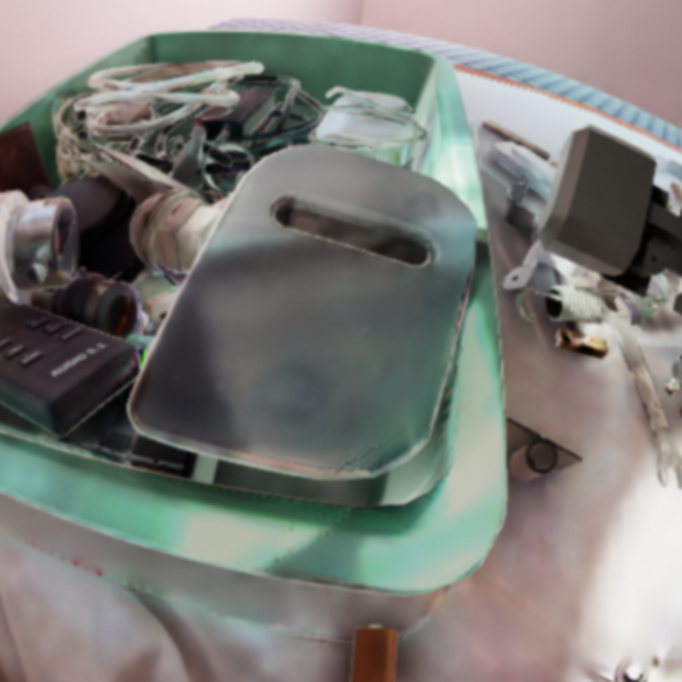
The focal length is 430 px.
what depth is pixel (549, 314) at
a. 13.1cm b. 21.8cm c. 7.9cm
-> b
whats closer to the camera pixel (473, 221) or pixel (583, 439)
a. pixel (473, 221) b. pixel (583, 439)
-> a
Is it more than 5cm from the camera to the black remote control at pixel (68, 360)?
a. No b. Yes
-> b
